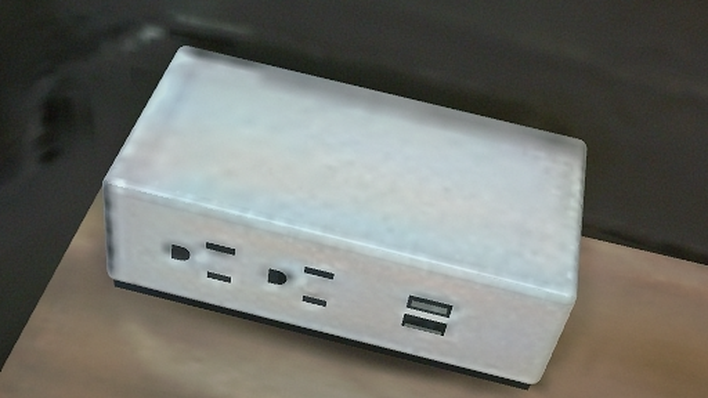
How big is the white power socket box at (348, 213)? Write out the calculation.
Real size ≈ 13.7 cm
Edges: (117, 156), (577, 270)
Size in pixels = √((577 − 117)² + (270 − 156)²) = 474 px
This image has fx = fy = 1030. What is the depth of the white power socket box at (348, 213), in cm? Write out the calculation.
Depth = focal length × real size ÷ size in pixels = 1030 × 13.7 ÷ 474 = 29.8 cm
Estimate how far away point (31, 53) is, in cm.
36.5
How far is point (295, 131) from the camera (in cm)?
32.1
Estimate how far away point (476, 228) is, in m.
0.30
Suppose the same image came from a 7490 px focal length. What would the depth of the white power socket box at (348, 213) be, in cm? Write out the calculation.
Depth = focal length × real size ÷ size in pixels = 7490 × 13.7 ÷ 474 = 216.5 cm
